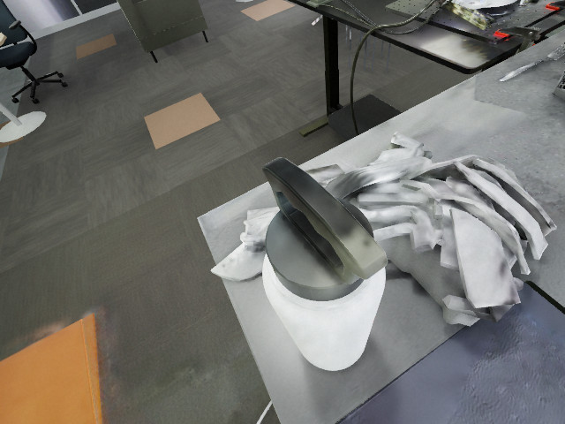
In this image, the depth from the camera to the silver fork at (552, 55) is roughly 61.2cm.
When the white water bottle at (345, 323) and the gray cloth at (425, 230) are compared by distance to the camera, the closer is the white water bottle.
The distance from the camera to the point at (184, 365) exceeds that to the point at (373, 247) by 115.2cm.
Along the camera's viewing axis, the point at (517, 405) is 28.7cm out.
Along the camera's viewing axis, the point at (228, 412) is 113.1cm out.
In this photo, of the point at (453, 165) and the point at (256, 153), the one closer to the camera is the point at (453, 165).
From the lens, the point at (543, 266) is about 35.9cm away.
